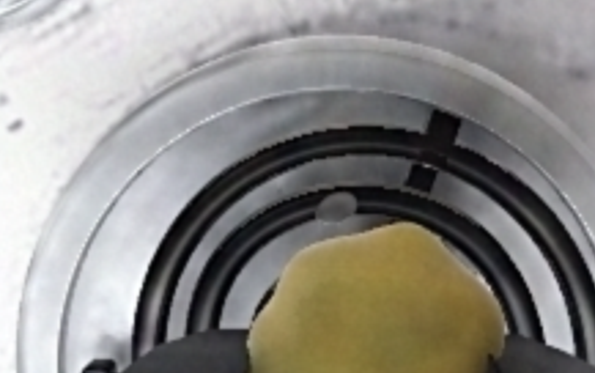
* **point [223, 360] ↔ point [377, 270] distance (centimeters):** 2.3
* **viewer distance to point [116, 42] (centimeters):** 20.0
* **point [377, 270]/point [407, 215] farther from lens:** point [407, 215]
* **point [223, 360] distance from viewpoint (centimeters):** 12.1
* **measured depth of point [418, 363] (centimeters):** 11.2
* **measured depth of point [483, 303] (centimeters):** 11.9
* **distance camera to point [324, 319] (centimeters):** 11.4
